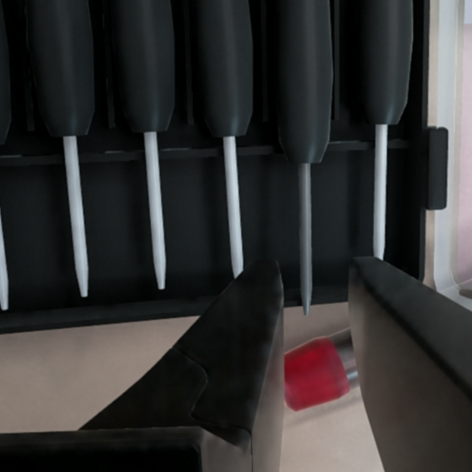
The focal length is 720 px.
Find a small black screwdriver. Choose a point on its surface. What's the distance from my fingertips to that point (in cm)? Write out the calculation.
Where the fingertips would meet: at (313, 291), depth ≈ 11.2 cm
Small black screwdriver: at (310, 13), depth ≈ 12.5 cm
Forward = object depth − fingertip depth = 12.5 − 11.2 = 1.3 cm
Right of the fingertips ≈ 0.1 cm
Down from the fingertips ≈ -4.7 cm
Distance = √(forward² + right² + down²) = √(1.3² + 0.1² + (-4.7)²) = 4.9 cm
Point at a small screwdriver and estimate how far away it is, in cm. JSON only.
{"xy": [214, 68], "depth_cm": 12.5}
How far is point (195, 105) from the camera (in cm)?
13.4
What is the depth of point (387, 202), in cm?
14.6
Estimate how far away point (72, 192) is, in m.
0.126
